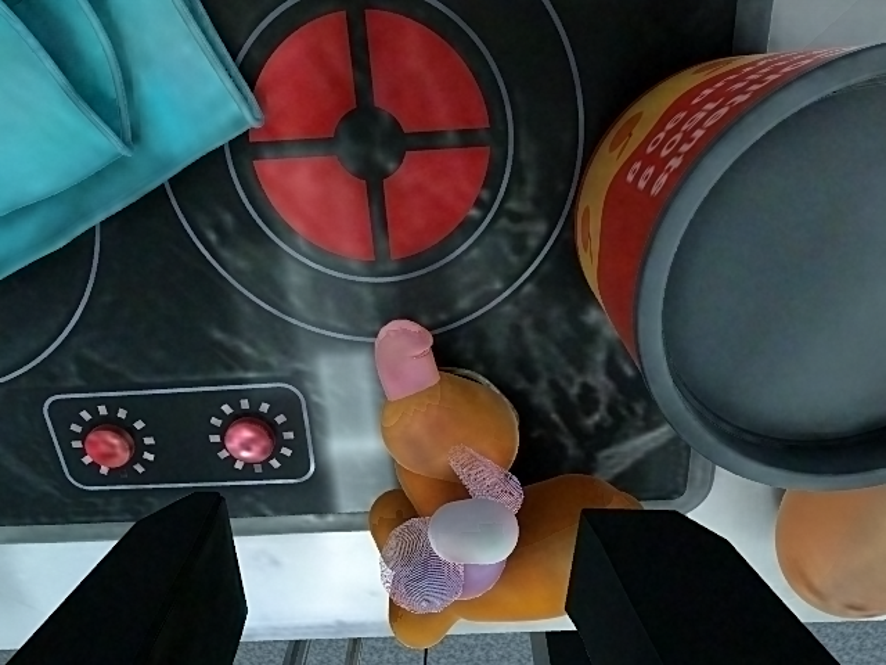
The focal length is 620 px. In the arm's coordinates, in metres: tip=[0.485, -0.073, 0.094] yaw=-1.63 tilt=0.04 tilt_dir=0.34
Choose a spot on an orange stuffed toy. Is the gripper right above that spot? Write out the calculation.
Orange stuffed toy: at (456, 450)
Spot straight below the gripper: (424, 414)
Offset right in the picture ≈ 0.007 m
Offset up in the picture ≈ -0.008 m
Picture right, in the arm's axes = (cos(yaw), sin(yaw)) = (cos(-1.63), sin(-1.63)) = (-0.059, -0.998)
Picture up, in the arm's axes = (-sin(yaw), cos(yaw)) = (0.998, -0.059)
Move = offset right × picture right + offset up × picture up = 0.007 × (-0.059, -0.998) + (-0.008) × (0.998, -0.059) = (-0.008, -0.007) m
Goal = tip + move = (0.485, -0.073) + (-0.008, -0.007) = (0.477, -0.080) m
Length of the move = √((-0.008)² + (-0.007)²) = 0.011 m
Lined up (within 0.02 m)? 0.011 < 0.02, so yes
